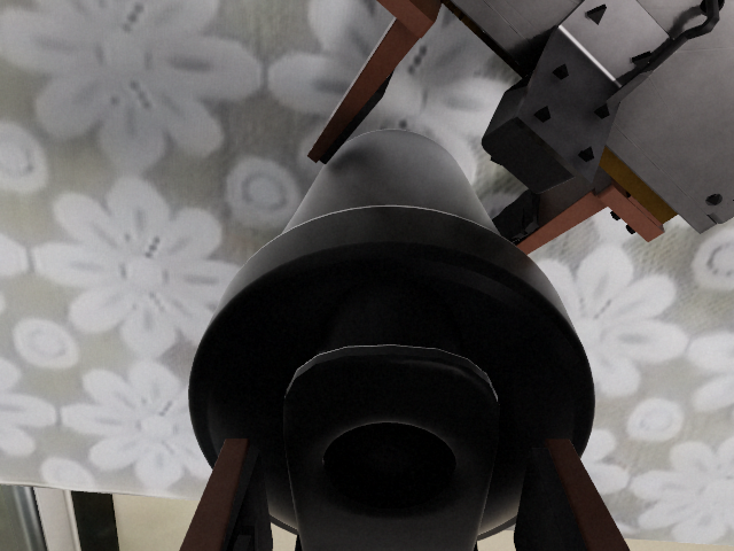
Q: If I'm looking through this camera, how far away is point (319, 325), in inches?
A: Around 4.1 in.
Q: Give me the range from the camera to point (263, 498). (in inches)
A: The camera is 4.0 in from point (263, 498).
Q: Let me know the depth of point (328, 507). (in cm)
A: 9.0 cm.
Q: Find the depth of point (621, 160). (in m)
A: Depth: 0.171 m.
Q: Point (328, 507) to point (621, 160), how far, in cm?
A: Best guess: 13.8 cm.
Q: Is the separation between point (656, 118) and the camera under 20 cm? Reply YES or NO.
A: YES.
